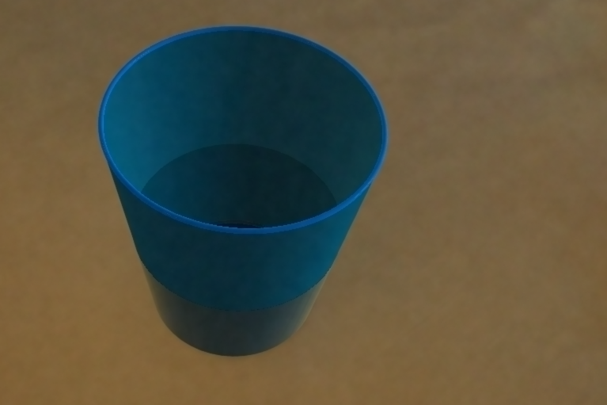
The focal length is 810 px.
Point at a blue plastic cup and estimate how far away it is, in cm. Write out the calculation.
Pixel: (247, 223)
Edge pixels: (208, 27), (306, 318)
Apparent size = sqrt((306 - 208)**2 + (318 - 27)**2) = 307 px
Real size ~ 9.6 cm
Depth = focal length * real size / apparent size = 810 * 9.6 / 307 = 25.3 cm
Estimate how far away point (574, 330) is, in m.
0.29
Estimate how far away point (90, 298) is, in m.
0.28
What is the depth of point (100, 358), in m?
0.26
